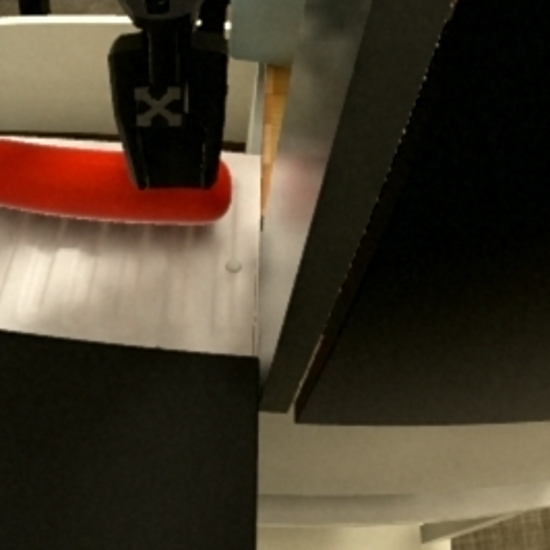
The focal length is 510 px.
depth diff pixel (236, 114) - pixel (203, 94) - 10.8 inches
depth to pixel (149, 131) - 5.3 inches
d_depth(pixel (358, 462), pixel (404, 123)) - 12.1 inches
